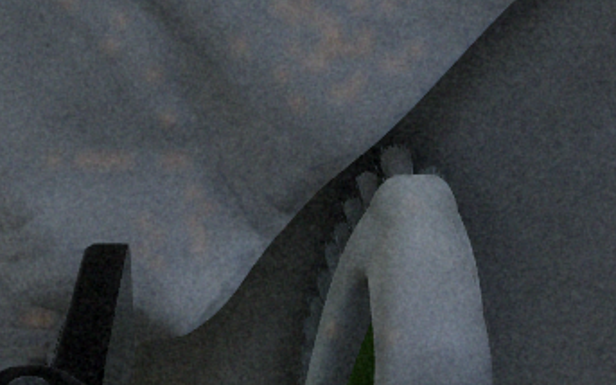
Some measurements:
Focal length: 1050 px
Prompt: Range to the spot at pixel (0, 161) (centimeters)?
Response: About 19.9 centimeters.

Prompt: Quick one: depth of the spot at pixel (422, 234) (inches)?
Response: 7.2 inches from the camera.

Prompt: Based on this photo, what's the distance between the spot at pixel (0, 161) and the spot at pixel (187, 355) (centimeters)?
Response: Around 6.6 centimeters.

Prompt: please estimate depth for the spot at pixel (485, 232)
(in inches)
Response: That's 9.0 inches.

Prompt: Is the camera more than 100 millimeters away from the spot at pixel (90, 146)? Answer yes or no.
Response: Yes.

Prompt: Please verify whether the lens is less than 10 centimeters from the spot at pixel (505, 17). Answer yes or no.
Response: No.

